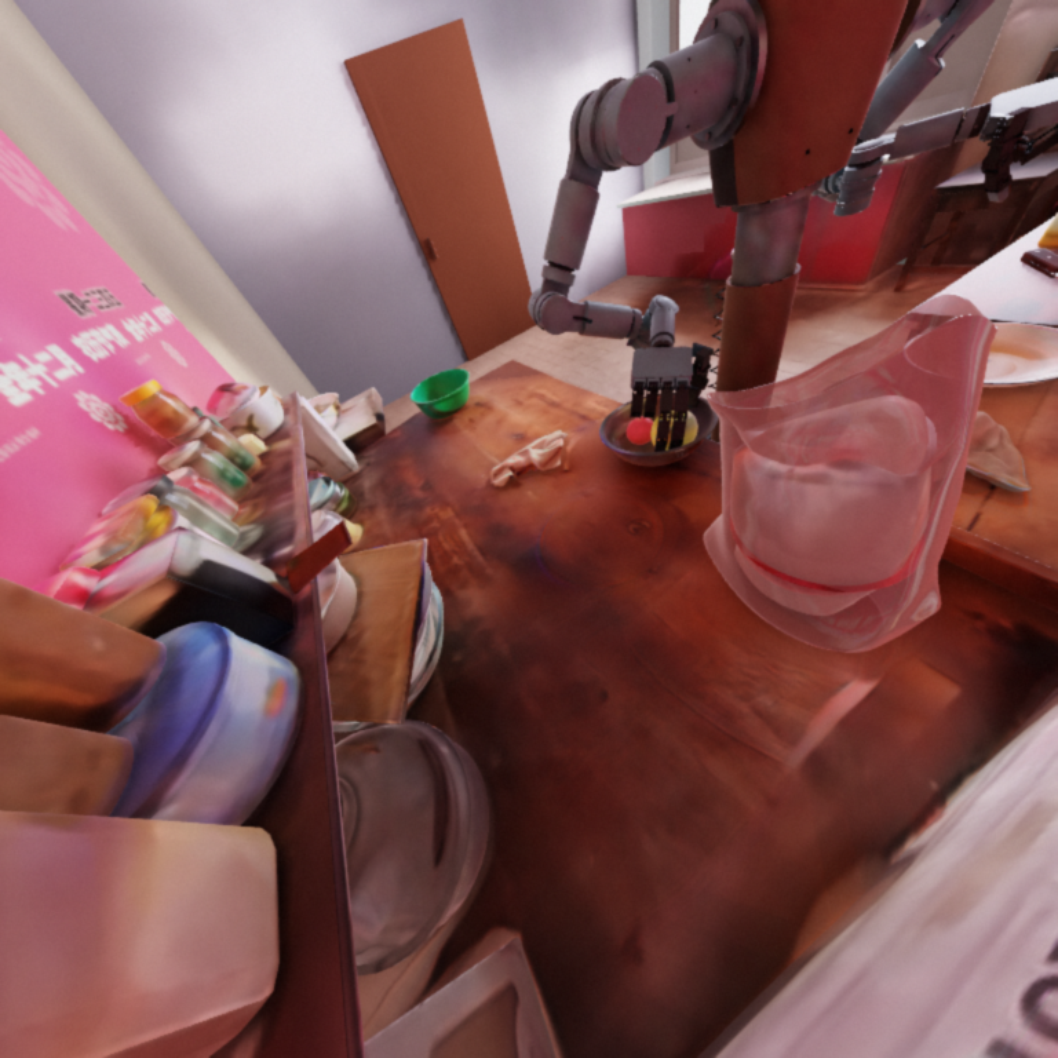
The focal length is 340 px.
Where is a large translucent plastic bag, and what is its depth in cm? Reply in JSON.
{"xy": [830, 460], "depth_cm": 34.4}
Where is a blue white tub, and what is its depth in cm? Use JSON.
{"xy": [185, 722], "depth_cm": 23.4}
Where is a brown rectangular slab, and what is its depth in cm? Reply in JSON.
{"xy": [385, 588], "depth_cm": 50.3}
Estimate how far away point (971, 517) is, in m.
0.41
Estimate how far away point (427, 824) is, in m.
0.34
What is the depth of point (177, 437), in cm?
61.6
